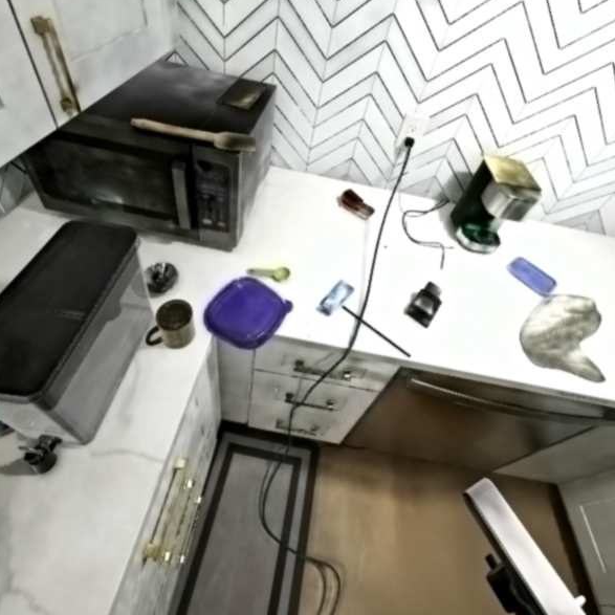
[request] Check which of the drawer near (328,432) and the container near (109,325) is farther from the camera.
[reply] The drawer is further away.
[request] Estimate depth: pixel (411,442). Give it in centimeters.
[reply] I'd say 144 cm.
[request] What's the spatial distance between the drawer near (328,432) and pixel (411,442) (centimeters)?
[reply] It comes to 31 cm.
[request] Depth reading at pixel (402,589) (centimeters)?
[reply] 150 cm or so.
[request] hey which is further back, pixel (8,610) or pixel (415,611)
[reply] Pixel (415,611) is more distant.
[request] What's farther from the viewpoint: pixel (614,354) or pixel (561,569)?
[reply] Pixel (561,569), it's more distant.
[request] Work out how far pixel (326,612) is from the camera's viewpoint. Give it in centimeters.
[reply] Somewhere near 144 cm.
